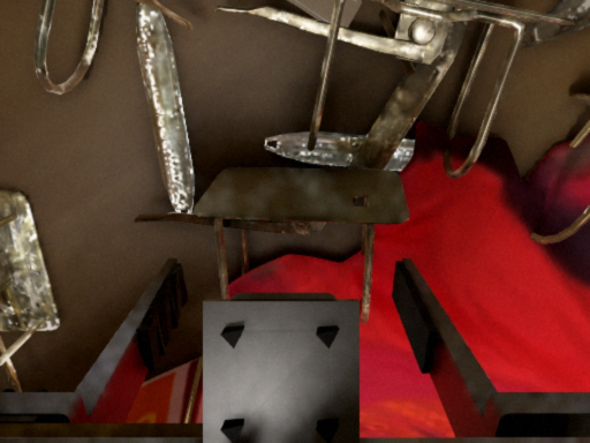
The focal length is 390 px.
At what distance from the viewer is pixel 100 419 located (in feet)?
0.346

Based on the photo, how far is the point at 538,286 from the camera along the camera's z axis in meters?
0.210

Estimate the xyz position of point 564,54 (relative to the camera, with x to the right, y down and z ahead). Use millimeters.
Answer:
(138, -85, 202)

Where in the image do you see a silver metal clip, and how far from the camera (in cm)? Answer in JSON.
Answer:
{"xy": [426, 43], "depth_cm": 17.0}

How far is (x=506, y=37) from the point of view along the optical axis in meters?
0.199

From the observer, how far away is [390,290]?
0.223 m

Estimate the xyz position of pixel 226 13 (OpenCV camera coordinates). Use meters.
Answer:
(-0.034, -0.103, 0.196)

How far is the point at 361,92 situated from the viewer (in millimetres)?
209

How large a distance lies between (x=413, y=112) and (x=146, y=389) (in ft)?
0.799

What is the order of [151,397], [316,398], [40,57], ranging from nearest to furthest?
[316,398] < [40,57] < [151,397]

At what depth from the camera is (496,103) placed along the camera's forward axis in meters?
0.162

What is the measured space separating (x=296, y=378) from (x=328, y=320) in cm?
1.2

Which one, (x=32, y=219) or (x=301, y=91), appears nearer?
(x=301, y=91)

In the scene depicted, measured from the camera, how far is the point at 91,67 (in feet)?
0.672

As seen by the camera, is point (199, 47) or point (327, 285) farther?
point (327, 285)

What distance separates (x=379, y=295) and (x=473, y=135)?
0.337 ft

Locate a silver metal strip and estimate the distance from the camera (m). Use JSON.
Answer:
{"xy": [154, 60], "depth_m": 0.200}

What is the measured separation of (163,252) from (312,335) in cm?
19.3

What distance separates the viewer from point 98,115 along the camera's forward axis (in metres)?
0.213
